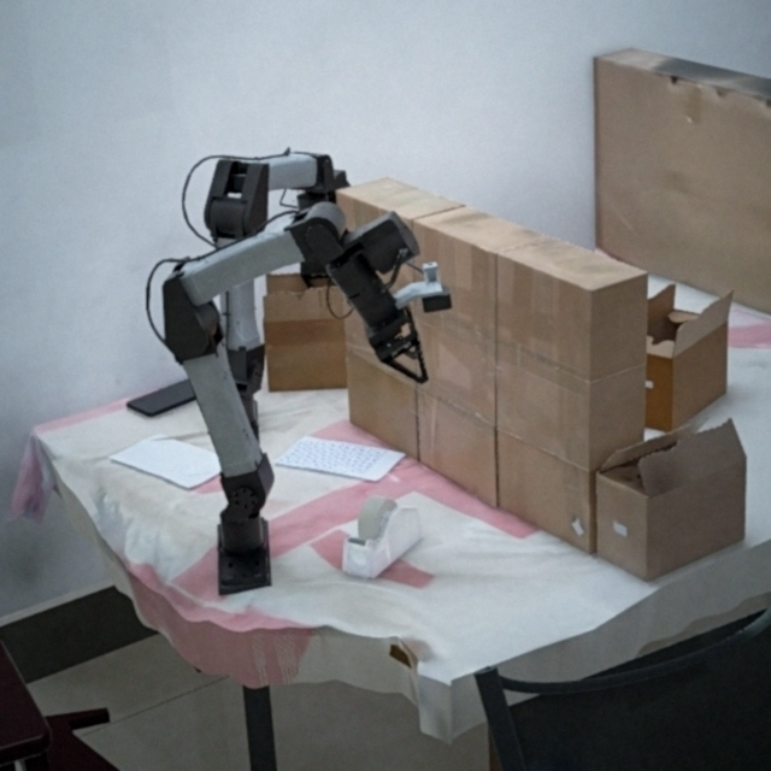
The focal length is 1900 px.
Input: Tell me if the open cardboard box at <681, 512> would slide into a 10cm opening without touching the sides.
Output: No.
Input: depth of the black phone
(in cm)
Output: 346cm.
Input: Work out whether the open cardboard box at <681, 512> or the white label sheet at <331, 453> is the more distant one.
Output: The white label sheet.
